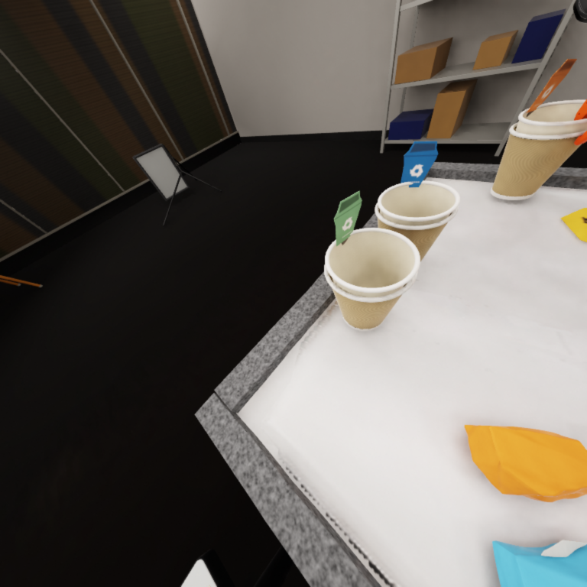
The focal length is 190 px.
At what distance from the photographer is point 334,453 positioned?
0.178m

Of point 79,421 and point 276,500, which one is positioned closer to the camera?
point 276,500

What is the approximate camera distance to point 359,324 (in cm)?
22.5

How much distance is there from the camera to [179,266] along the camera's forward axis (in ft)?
5.593

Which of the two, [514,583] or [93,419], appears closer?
[514,583]

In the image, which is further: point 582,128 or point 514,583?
point 582,128

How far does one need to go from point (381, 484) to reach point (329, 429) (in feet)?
0.174

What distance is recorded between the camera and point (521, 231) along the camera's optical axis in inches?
10.99

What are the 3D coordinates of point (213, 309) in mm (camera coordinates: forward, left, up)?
(1304, 535, -110)

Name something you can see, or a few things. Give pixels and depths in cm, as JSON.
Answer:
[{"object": "orange crumpled paper", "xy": [533, 475], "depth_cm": 12.1}, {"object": "beige paper cup", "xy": [360, 318], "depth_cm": 20.8}]

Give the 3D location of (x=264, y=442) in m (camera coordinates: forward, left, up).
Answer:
(0.195, 0.029, -0.149)

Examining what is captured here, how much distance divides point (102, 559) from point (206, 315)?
1004mm

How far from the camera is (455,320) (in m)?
0.225

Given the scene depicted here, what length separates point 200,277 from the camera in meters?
1.549

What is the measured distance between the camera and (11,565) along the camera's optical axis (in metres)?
0.737

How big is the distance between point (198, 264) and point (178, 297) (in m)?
0.345

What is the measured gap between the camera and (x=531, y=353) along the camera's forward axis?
0.626 feet

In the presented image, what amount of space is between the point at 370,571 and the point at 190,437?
3.275ft
